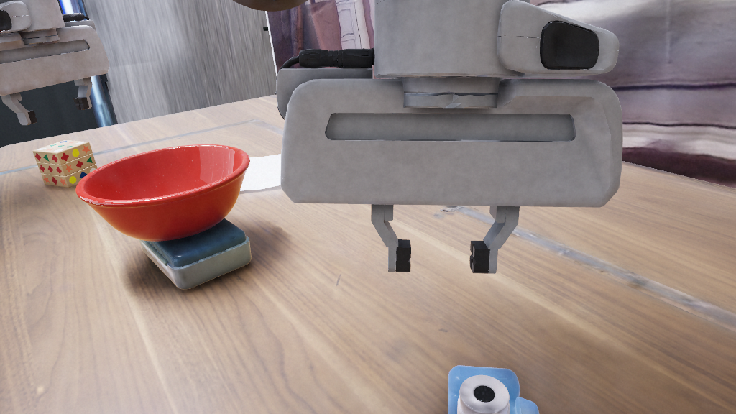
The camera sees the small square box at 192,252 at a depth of 46.0cm.
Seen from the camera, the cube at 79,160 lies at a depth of 75.8cm.
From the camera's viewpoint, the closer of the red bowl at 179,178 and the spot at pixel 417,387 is the spot at pixel 417,387.
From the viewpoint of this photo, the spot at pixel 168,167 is 56.9cm away.
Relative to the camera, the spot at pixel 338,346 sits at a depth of 38.1cm.
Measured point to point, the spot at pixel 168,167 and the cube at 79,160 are 28.7cm apart.
